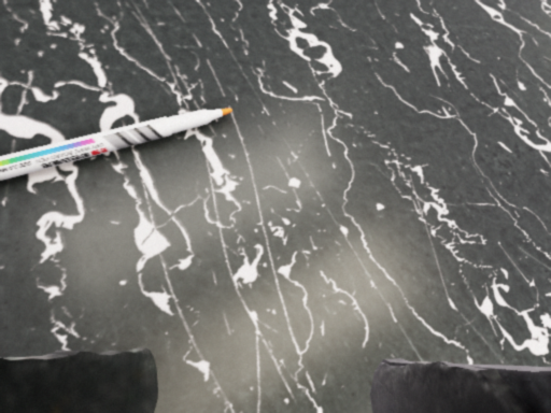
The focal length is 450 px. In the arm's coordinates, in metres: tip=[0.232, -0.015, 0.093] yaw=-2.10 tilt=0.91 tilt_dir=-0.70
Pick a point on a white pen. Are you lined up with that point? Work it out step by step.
White pen: at (26, 157)
Going straight down, the gripper lands at: (217, 382)
Gap right in the image: about -0.093 m
Gap up in the image: about 0.093 m
Image right, in the arm's axes = (cos(yaw), sin(yaw)) = (cos(-2.10), sin(-2.10)) = (-0.505, -0.863)
Image up, in the arm's axes = (-sin(yaw), cos(yaw)) = (0.863, -0.505)
Move = gap right * image right + gap up * image up = -0.093 * (-0.505, -0.863) + 0.093 * (0.863, -0.505) = (0.127, 0.033) m
New position = tip + move = (0.232, -0.015) + (0.127, 0.033) = (0.359, 0.018) m
Length of the move = sqrt(0.127^2 + 0.033^2) = 0.131 m
Lined up (within 0.02 m)? 0.131 >= 0.02, so no
